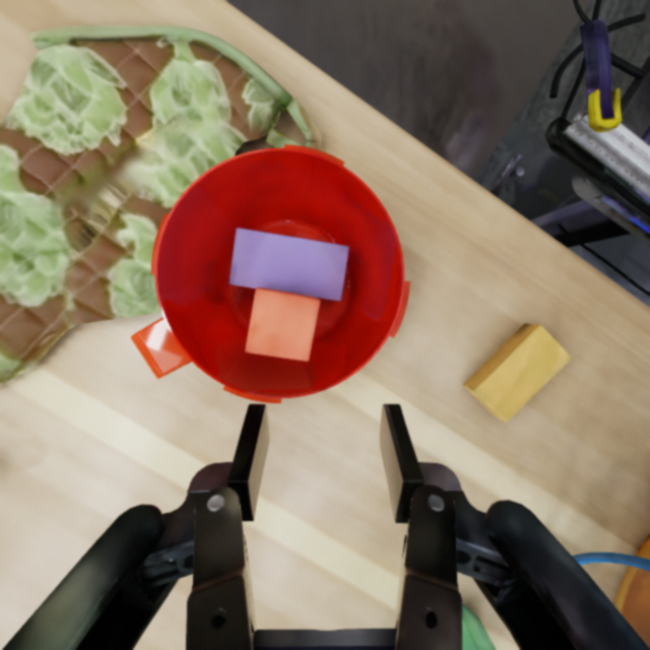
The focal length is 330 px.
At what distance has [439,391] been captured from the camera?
0.910 ft

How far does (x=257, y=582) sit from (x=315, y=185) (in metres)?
0.32

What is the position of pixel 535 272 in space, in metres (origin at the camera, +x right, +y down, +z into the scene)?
(0.173, -0.043, 0.274)

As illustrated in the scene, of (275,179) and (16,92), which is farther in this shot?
(16,92)

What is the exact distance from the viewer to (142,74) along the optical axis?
22.4cm

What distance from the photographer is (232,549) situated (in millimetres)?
83

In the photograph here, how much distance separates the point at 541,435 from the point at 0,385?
439 mm

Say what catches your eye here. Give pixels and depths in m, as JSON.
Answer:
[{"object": "red block", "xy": [273, 333], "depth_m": 0.184}, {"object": "purple block", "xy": [277, 254], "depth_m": 0.220}, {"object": "yellow block", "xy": [492, 386], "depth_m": 0.259}]

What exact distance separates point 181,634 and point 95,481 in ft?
0.49

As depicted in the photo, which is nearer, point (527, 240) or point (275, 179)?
point (275, 179)

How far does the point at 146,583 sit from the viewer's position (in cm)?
9.0

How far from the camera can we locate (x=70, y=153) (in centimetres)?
23.1

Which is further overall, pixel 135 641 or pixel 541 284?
pixel 541 284

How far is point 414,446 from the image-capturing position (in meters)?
0.28

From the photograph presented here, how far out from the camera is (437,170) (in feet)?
0.86

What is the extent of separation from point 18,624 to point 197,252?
34.0 centimetres

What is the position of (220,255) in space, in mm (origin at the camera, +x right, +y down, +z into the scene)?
(-77, -51, 246)

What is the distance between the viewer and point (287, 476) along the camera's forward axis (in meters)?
0.28
